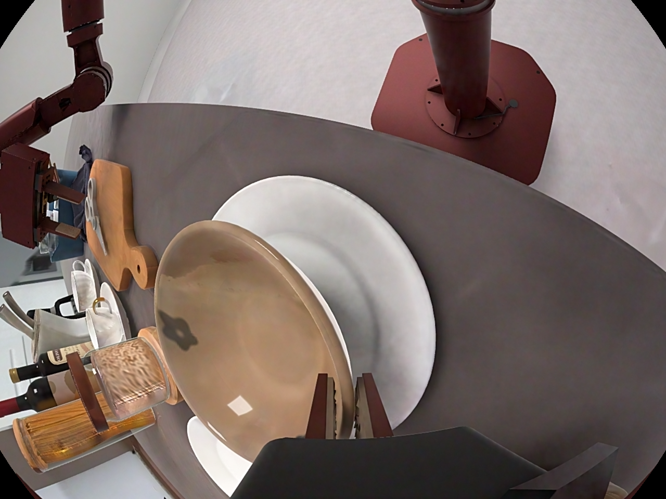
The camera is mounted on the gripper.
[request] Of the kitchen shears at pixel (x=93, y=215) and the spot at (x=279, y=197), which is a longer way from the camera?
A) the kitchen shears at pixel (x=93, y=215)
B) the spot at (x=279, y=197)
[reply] A)
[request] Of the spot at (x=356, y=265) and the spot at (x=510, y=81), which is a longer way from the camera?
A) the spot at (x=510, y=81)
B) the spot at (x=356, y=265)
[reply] A)
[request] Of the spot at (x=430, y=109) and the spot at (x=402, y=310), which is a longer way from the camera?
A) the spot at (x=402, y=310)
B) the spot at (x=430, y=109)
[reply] B)
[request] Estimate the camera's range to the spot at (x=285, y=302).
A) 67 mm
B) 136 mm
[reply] B)
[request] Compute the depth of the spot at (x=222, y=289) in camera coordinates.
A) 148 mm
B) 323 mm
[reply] A)
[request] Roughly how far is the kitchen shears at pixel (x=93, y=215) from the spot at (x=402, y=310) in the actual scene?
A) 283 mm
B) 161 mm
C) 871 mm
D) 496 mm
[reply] D)
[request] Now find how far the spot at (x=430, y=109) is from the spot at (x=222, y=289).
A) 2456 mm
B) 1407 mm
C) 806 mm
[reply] C)
